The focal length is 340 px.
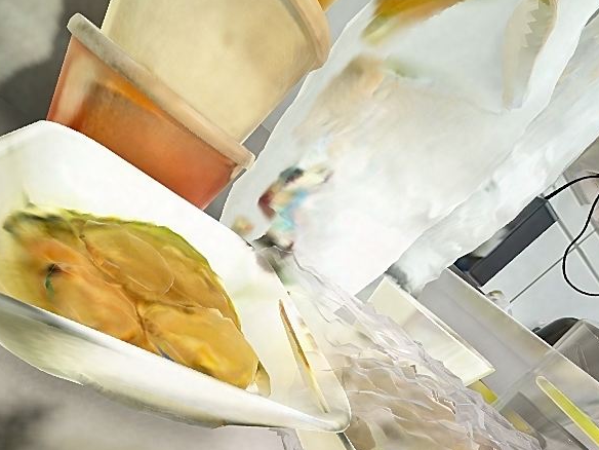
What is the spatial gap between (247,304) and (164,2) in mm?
172

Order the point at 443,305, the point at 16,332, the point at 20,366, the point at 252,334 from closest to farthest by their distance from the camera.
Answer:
1. the point at 16,332
2. the point at 20,366
3. the point at 252,334
4. the point at 443,305

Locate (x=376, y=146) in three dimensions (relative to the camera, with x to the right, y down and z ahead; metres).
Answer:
(0.042, -0.045, 0.233)

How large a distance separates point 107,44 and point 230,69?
6.8 centimetres

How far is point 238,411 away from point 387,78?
0.696 feet

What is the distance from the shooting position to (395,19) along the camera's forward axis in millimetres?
245

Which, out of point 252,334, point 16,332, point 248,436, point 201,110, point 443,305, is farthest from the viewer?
point 443,305

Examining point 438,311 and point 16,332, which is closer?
point 16,332

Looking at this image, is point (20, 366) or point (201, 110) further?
point (201, 110)

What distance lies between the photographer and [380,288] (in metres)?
0.313

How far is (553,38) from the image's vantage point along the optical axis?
0.242 metres

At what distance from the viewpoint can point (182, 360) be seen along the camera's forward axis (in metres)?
0.102

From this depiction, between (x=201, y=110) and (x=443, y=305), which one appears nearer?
(x=201, y=110)

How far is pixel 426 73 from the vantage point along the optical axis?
239 millimetres

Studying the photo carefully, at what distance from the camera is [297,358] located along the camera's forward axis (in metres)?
0.148

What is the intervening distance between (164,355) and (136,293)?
0.032 m

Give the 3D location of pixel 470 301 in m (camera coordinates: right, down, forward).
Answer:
(0.161, 0.082, 0.371)

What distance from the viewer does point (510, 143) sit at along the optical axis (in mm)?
271

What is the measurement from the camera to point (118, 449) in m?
0.087

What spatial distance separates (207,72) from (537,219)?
0.487m

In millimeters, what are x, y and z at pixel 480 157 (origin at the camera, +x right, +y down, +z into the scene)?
(111, -39, 259)

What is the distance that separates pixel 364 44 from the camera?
246 millimetres

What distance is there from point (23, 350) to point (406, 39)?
0.253 meters
